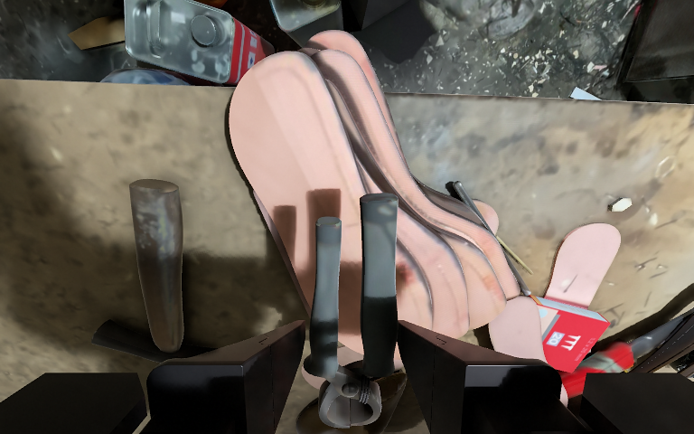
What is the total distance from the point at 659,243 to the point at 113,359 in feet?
1.77

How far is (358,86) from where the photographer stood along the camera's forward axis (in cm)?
16.1

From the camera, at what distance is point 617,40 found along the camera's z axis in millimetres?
622

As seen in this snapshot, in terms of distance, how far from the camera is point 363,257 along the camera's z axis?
0.421ft

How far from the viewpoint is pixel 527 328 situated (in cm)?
25.0

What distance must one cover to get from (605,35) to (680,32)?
0.426 ft

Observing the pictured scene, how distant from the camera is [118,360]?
0.973 feet

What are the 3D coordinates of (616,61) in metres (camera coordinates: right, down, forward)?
(0.627, -0.360, 0.637)

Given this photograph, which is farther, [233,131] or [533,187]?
[533,187]

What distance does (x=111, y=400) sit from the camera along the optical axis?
0.07 metres

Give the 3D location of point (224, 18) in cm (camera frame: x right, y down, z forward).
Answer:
(-18.4, -29.8, 41.3)

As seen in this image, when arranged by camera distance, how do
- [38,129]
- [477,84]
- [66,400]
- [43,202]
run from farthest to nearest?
[477,84], [43,202], [38,129], [66,400]

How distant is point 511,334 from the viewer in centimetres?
25.2

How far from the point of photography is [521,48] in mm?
625

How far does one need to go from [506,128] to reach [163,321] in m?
0.32

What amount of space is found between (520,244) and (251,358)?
0.23m

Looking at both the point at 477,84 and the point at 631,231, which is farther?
the point at 477,84
